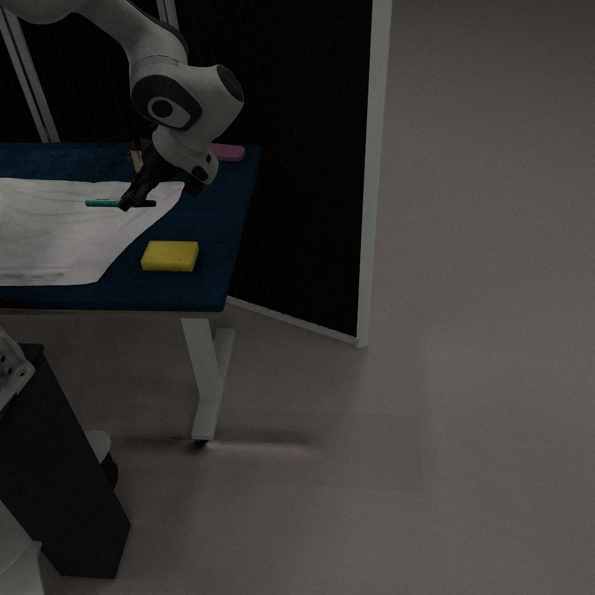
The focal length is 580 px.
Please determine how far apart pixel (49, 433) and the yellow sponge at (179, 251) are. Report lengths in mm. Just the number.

429

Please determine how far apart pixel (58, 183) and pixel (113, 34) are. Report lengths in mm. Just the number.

606

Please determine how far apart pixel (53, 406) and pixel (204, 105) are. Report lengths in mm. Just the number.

634

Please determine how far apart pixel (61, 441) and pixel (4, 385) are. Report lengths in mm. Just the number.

233

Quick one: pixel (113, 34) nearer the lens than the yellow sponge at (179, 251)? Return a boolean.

True

